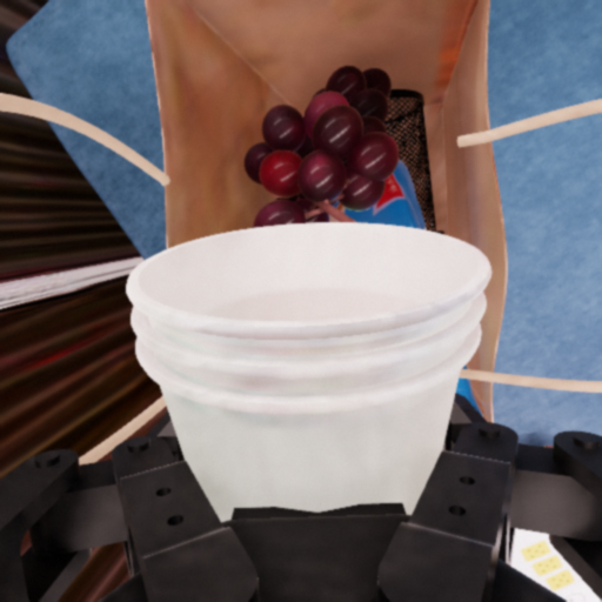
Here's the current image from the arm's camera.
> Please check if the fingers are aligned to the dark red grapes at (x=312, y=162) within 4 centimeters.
Nope.
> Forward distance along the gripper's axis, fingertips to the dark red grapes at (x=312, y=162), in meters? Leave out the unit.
0.049
